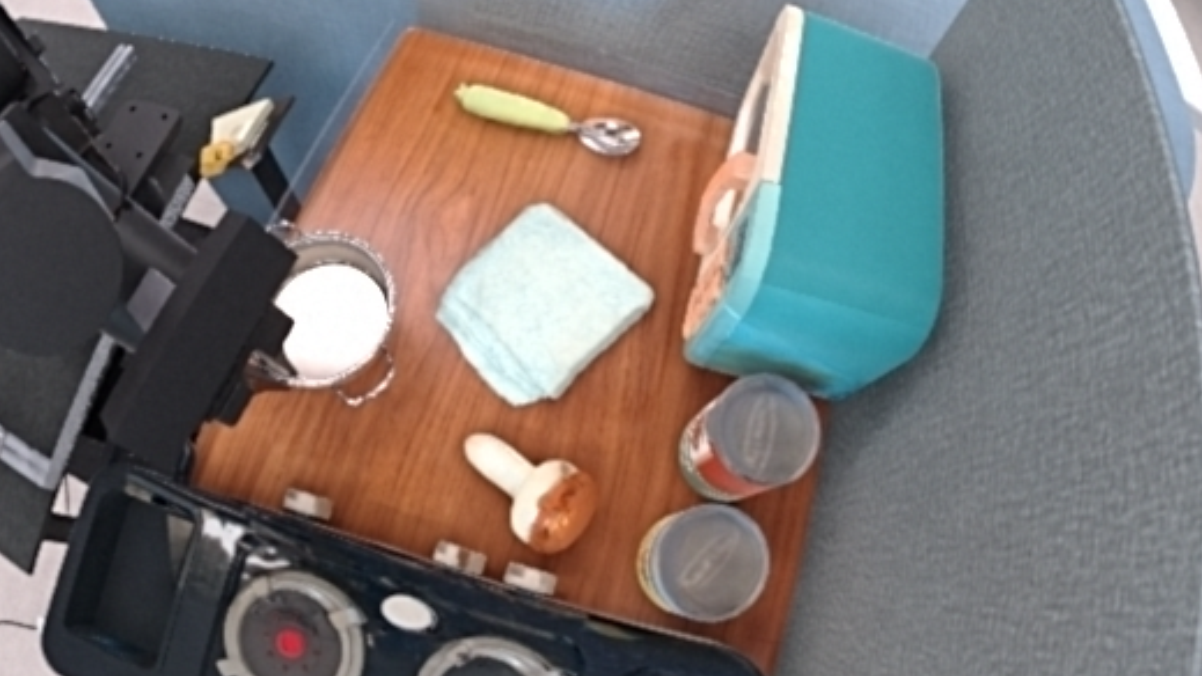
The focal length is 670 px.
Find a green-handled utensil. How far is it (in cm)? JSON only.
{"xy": [512, 107], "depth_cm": 50.1}
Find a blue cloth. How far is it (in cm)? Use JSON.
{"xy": [536, 309], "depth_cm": 44.5}
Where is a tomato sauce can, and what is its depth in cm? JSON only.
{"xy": [709, 471], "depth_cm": 36.4}
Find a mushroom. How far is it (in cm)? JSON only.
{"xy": [536, 494], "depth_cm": 36.0}
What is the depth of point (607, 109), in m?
0.53
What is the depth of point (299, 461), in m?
0.39
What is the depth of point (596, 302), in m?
0.45
